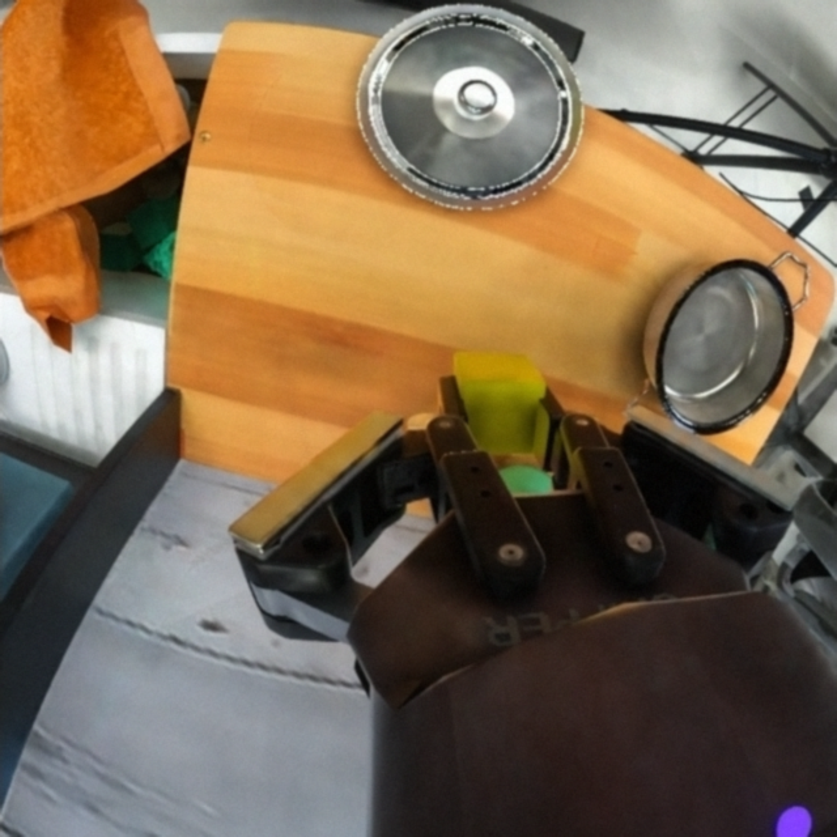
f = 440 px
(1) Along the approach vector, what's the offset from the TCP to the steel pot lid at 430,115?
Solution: ~4.4 cm.
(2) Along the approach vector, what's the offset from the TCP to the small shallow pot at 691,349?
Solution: ~5.1 cm.
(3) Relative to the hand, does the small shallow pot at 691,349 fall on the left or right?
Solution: Right.
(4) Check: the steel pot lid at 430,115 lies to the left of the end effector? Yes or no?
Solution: Yes.
